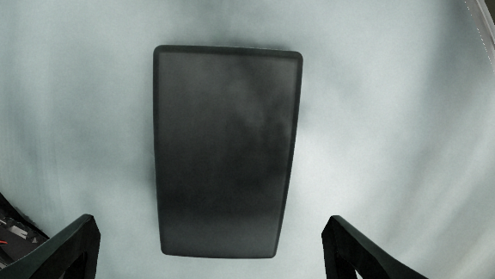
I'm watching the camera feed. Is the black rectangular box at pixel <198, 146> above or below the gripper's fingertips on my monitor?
Above
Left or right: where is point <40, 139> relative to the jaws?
Left
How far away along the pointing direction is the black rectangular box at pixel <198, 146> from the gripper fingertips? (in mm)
39 mm
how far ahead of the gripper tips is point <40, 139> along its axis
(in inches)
2.3 in
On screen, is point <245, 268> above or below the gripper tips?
Below
